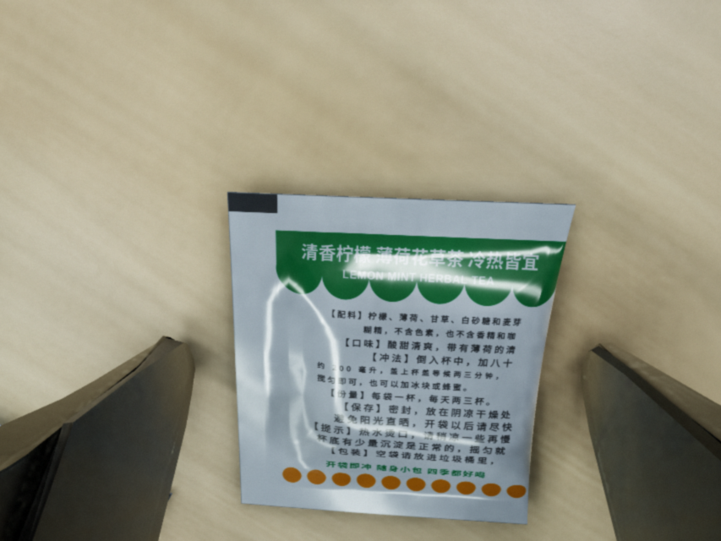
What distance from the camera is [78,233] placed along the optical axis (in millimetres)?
146

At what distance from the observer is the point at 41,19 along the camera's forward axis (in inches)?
5.11

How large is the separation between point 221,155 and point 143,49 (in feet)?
0.082

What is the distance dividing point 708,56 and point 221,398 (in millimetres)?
124

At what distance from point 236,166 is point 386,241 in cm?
3.5

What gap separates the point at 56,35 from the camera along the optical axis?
131mm

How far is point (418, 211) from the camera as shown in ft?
0.444

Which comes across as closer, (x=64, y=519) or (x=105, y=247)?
(x=64, y=519)

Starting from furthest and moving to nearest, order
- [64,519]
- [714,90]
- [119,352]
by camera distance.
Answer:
1. [119,352]
2. [714,90]
3. [64,519]

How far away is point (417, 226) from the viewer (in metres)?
0.137

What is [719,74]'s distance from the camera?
13.0 cm

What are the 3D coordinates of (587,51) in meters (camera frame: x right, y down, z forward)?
(0.043, -0.041, 0.129)

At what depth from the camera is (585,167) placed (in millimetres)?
137

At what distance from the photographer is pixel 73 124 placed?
13.7cm

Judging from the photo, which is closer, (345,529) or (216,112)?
(216,112)

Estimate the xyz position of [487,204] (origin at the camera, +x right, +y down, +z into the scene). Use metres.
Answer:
(0.025, -0.013, 0.134)

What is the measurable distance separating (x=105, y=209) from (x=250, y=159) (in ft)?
0.111
